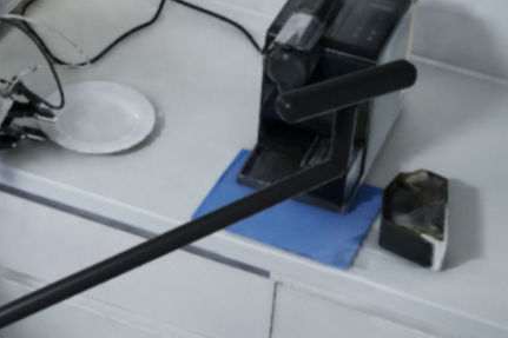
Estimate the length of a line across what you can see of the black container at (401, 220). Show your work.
Physical span ≈ 10.0 cm
Edge pixels: (379, 220), (447, 220)
Span in the image = 447 - 379 = 68 px
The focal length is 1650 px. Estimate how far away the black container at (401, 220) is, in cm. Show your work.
Distance from the camera = focal length · physical span / span in the image = 1650 · 10.0 / 68 = 242.6 cm
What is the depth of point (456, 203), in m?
2.531
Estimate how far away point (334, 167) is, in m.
1.868
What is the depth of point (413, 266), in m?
2.419
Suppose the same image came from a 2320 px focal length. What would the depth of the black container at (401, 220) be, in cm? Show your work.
Distance from the camera = focal length · physical span / span in the image = 2320 · 10.0 / 68 = 341.2 cm
